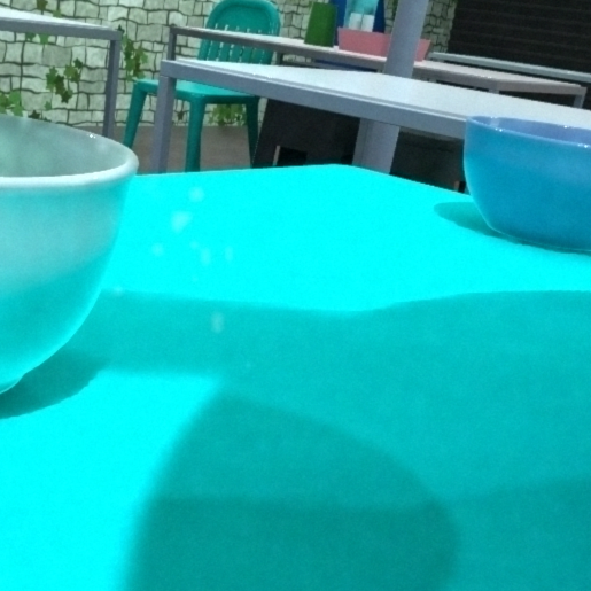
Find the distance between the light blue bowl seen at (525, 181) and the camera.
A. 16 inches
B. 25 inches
A
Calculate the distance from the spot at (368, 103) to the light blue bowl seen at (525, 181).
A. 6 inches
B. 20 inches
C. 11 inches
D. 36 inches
D
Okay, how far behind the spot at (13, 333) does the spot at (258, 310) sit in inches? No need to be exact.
4 inches.
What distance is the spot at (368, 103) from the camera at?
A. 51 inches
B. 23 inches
A
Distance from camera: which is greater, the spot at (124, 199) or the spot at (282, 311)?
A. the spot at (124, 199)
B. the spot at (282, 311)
B
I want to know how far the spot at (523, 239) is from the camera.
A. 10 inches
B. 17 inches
B
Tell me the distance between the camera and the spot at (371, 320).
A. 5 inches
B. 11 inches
B
